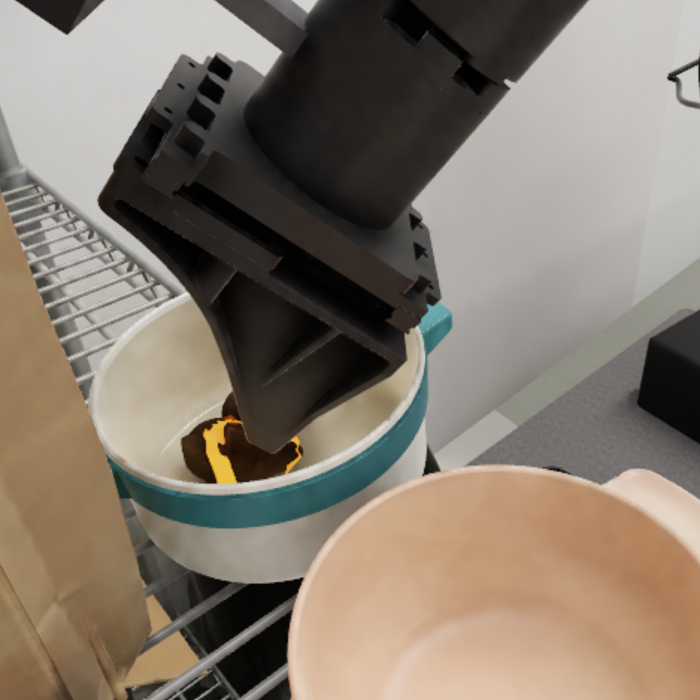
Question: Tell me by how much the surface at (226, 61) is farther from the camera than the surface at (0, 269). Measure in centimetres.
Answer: 6.3

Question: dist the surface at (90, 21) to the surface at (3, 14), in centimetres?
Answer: 7.2

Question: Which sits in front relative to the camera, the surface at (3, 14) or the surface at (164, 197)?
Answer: surface at (164, 197)

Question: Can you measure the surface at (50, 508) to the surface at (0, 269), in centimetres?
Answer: 6.5

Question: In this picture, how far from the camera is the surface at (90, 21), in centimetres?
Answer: 68.1

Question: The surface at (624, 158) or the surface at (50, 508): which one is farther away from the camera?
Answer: surface at (624, 158)

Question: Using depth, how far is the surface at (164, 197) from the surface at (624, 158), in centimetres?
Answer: 136.8

